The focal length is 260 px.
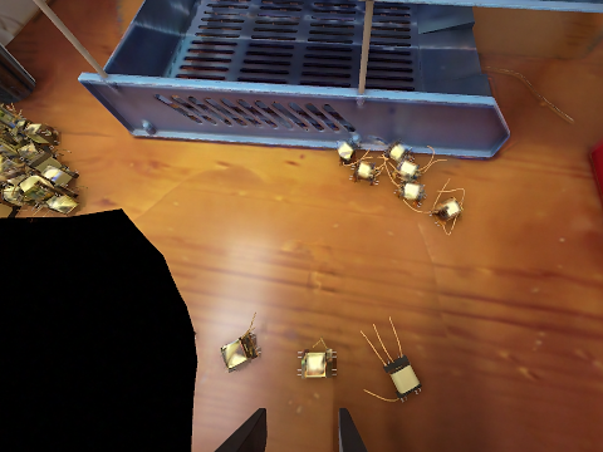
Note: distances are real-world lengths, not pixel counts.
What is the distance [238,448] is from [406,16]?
0.405 metres

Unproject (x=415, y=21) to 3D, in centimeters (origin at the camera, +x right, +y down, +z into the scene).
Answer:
(13.8, -23.8, 28.9)

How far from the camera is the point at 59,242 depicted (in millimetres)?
17

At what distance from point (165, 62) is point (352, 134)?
22.2 centimetres

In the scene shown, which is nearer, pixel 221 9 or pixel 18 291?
pixel 18 291

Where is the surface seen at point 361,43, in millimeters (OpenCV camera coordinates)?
(72, -203, 285)

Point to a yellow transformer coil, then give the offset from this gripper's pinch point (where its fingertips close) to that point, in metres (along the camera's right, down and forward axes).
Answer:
(402, 374), offset (0.062, 0.012, 0.047)

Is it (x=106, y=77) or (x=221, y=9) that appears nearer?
(x=106, y=77)

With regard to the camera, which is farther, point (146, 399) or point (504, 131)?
point (504, 131)

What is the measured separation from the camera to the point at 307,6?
31.8cm

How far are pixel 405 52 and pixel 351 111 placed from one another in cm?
14.4

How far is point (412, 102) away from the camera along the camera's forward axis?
0.185 metres

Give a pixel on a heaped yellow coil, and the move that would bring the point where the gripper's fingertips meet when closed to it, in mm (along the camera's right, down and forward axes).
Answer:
(29,185), offset (-197, -109, 119)

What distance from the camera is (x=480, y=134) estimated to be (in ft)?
0.652

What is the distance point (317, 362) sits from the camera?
0.163 m

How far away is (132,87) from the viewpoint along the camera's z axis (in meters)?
0.223

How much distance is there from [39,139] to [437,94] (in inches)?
13.52

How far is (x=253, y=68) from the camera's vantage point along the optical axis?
28.6 cm

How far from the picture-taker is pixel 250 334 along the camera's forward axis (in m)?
0.187
